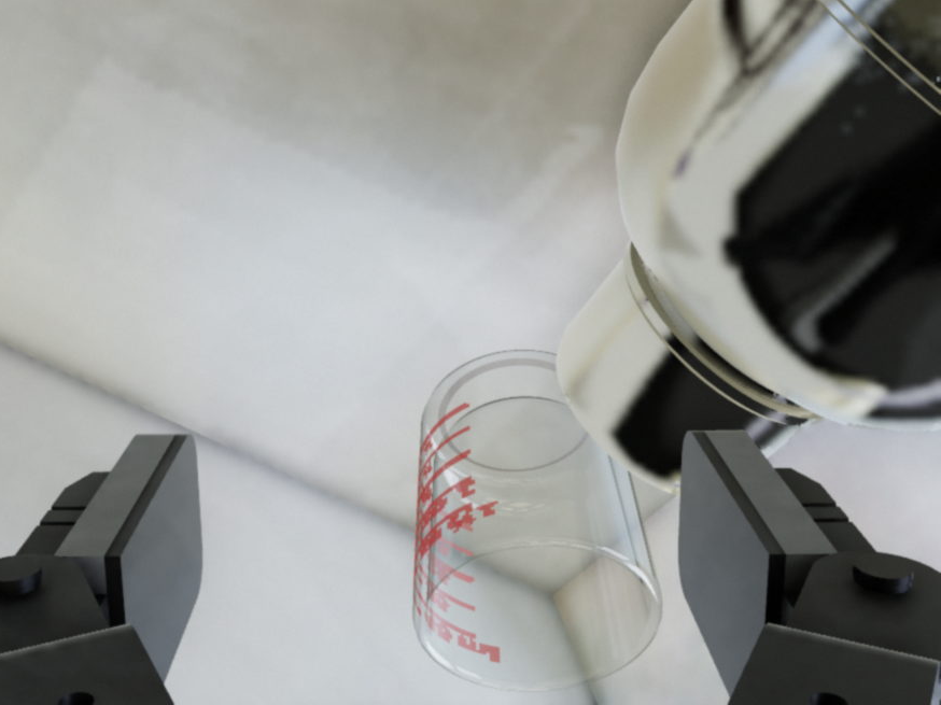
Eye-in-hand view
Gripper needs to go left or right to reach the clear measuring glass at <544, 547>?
The lateral correction needed for the clear measuring glass at <544, 547> is to the right.
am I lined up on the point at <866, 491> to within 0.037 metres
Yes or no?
No
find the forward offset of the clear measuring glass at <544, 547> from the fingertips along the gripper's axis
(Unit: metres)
The remaining forward travel before the fingers are even with the clear measuring glass at <544, 547> is 0.088 metres.
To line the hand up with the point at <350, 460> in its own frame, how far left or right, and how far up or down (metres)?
The in-plane displacement from the gripper axis to the point at <350, 460> amounts to 0.018 metres left and 0.036 metres down.
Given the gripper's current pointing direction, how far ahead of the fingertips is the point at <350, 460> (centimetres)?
Moving straight along its axis, the tool tip reaches the level of the point at <350, 460> after 10.5 centimetres.
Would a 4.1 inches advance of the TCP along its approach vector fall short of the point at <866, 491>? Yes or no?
No
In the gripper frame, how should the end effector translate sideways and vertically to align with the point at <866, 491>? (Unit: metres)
The sideways and vertical offset from the gripper's axis to the point at <866, 491> is 0.085 metres right and 0.031 metres down.
